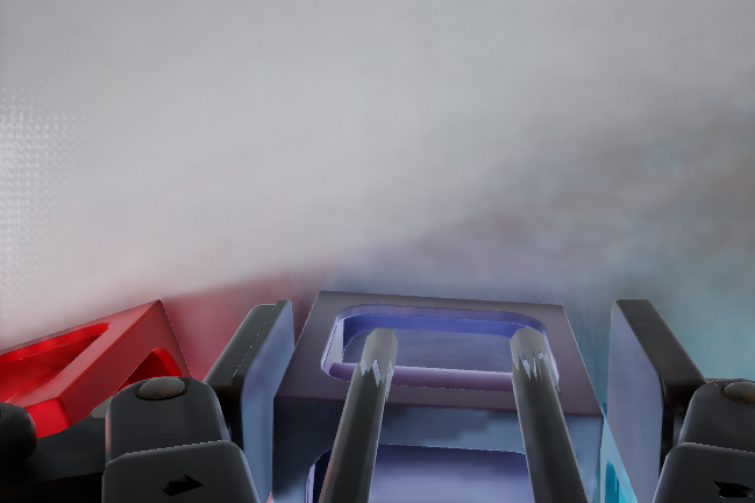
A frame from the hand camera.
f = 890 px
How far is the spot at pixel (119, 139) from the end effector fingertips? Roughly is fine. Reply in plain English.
Distance from the claw tips to the spot at pixel (119, 139) is estimated at 3 in.
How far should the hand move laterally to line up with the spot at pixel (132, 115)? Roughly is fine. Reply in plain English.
The arm's lateral step to align the jaws with the spot at pixel (132, 115) is 2 in to the left.
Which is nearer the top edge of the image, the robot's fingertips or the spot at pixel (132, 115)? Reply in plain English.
The spot at pixel (132, 115) is closer to the top edge than the robot's fingertips.
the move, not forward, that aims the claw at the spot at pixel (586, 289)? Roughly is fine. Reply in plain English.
To point right at the spot at pixel (586, 289), I need to shift 1 in to the right and 0 in up.
